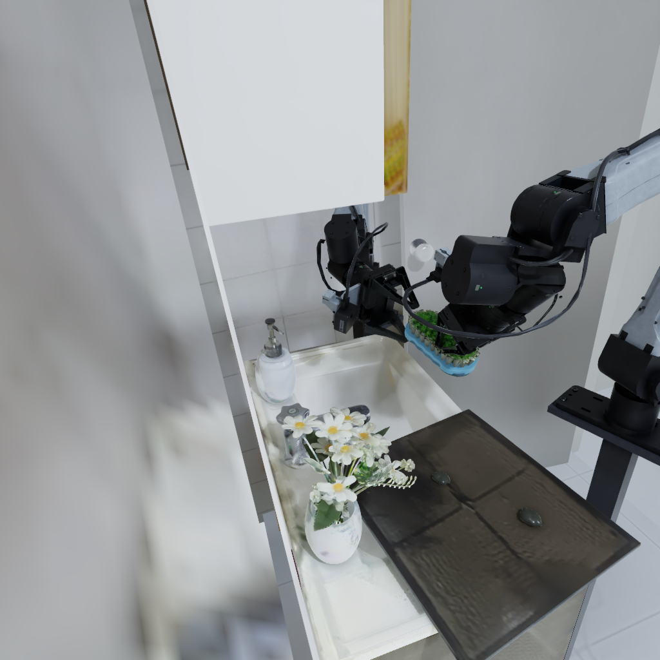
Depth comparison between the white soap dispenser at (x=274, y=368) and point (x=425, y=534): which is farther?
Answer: white soap dispenser at (x=274, y=368)
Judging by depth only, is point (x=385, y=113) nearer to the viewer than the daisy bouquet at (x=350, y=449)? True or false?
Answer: True
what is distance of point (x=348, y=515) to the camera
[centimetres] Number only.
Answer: 45.5
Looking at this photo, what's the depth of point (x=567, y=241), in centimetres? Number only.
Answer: 42.5
